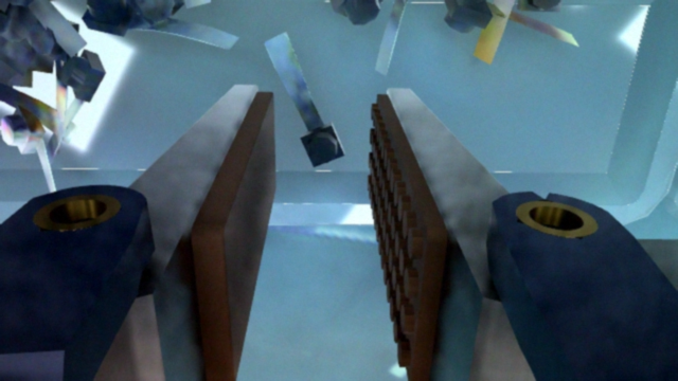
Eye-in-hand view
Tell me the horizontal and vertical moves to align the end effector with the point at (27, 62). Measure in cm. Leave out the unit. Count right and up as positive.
[-5.8, 1.4]
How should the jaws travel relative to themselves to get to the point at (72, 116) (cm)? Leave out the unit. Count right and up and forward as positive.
[-5.2, 0.3, 1.2]
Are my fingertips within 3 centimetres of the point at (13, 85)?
no
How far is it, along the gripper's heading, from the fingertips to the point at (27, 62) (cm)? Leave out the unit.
1.2
